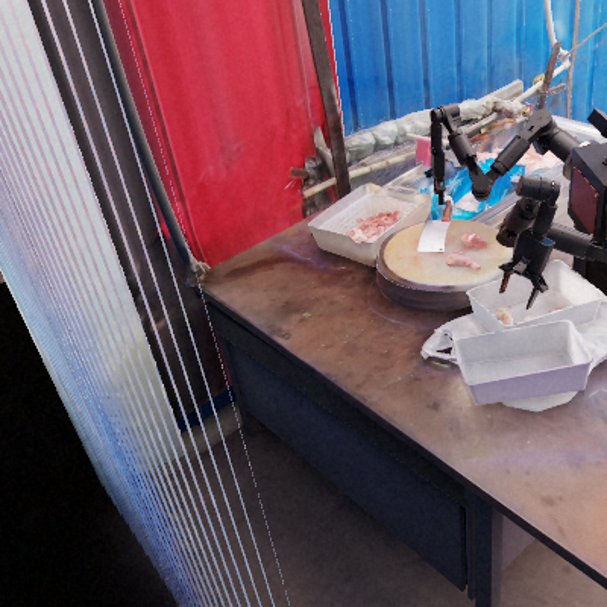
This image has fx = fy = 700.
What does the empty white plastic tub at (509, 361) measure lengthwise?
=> 34 cm
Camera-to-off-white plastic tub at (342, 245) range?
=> 253 cm
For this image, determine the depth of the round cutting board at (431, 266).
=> 227 cm
